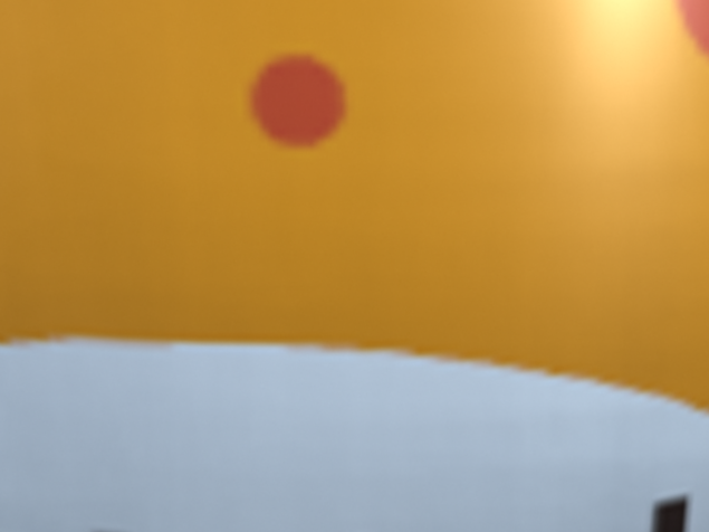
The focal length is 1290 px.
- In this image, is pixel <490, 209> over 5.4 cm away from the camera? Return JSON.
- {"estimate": false}
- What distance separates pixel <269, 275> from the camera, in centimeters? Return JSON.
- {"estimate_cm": 3.6}
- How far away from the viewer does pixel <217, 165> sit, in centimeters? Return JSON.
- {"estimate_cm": 3.5}
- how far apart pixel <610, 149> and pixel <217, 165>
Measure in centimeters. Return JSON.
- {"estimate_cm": 1.1}
